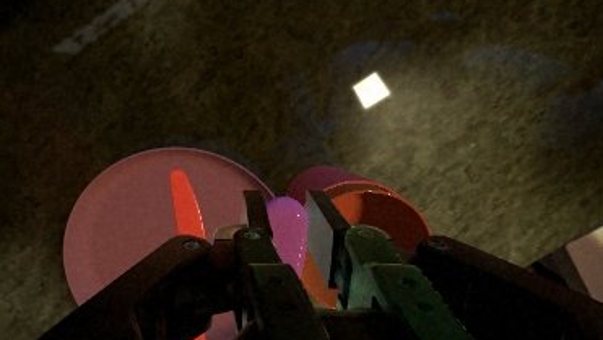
closest between the spot at pixel (108, 314) and the plastic knife at (186, 222) ... the spot at pixel (108, 314)
range to the spot at pixel (389, 248) ... 12.7 cm
the spot at pixel (275, 314) distance to camera ... 8.6 cm
distance camera to the spot at pixel (403, 300) ... 9.8 cm
the plastic knife at (186, 222) ↔ the spot at pixel (353, 305) distance ... 22.6 cm
the spot at pixel (306, 322) distance to camera ... 8.6 cm
3D distance between the spot at pixel (436, 277) and the spot at pixel (403, 300) ... 3.5 cm
